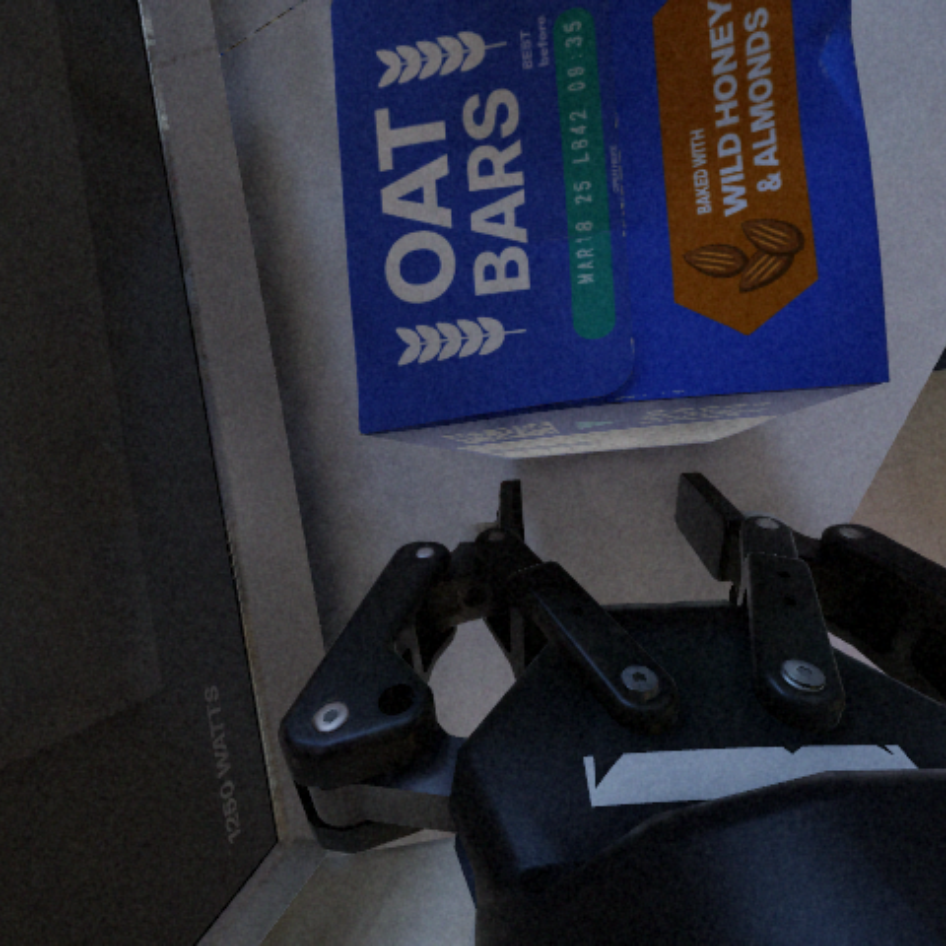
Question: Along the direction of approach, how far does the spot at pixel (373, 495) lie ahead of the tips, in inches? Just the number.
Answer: 2.5

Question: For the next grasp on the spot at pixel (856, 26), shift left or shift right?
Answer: right

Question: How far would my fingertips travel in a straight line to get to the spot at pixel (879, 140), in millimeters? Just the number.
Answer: 194

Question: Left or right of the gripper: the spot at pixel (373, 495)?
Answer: left

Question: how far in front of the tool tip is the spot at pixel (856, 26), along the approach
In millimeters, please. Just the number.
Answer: 96

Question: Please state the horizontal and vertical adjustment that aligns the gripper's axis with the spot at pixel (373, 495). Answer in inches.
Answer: left: 4.1 and down: 1.2

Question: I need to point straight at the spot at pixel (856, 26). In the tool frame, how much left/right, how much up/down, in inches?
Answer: right: 4.6 and up: 6.9

